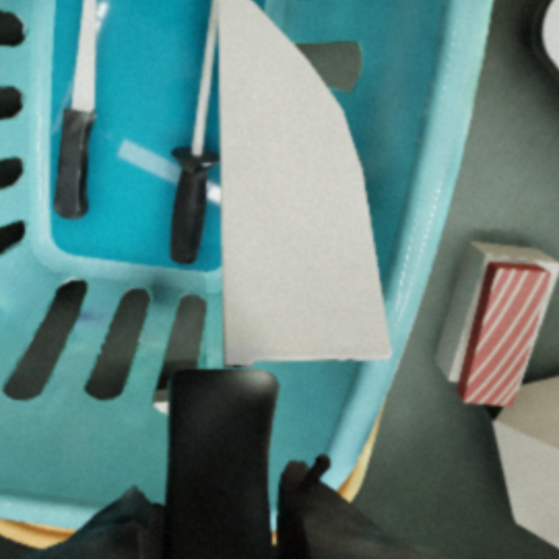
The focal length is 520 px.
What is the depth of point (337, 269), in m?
0.079
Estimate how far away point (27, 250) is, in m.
0.268
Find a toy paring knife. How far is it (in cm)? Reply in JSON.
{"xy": [75, 118], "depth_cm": 24.2}
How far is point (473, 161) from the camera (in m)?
0.253
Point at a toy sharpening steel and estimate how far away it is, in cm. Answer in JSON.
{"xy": [184, 229], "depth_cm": 25.1}
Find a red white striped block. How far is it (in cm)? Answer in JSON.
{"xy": [527, 289], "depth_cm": 23.8}
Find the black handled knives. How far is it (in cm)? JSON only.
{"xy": [287, 153], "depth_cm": 8.9}
